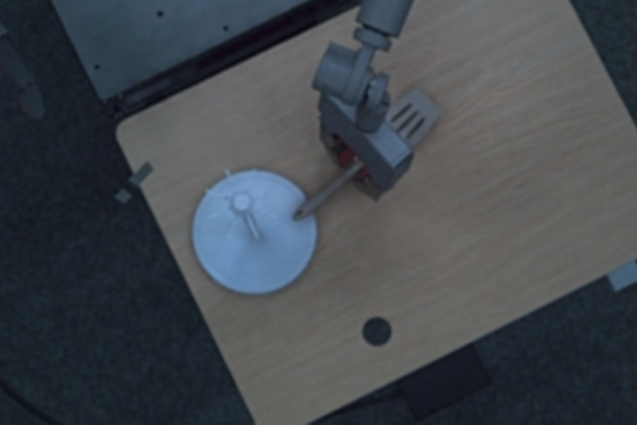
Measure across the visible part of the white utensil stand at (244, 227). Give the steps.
Real size: about 21.0 cm
Opposite edges: (198, 206), (311, 259)
Size in pixels = sqrt((311 - 198)^2 + (259 - 206)^2) = 125 px
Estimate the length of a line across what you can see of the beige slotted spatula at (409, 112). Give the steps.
Real size: about 7.4 cm
Opposite edges: (397, 100), (427, 130)
Size in pixels = sqrt((427 - 397)^2 + (130 - 100)^2) = 42 px
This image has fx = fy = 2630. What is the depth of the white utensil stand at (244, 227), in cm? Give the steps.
Distance from the camera = focal length * real size / size in pixels = 2630 * 21.0 / 125 = 441.8 cm
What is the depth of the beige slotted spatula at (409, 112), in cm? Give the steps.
Distance from the camera = focal length * real size / size in pixels = 2630 * 7.4 / 42 = 463.4 cm
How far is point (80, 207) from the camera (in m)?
5.05
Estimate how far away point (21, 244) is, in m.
5.04
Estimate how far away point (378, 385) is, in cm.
437.4
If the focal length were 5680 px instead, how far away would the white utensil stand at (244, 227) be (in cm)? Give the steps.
Distance from the camera = focal length * real size / size in pixels = 5680 * 21.0 / 125 = 954.2 cm
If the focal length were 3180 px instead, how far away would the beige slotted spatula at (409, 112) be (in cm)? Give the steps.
Distance from the camera = focal length * real size / size in pixels = 3180 * 7.4 / 42 = 560.3 cm
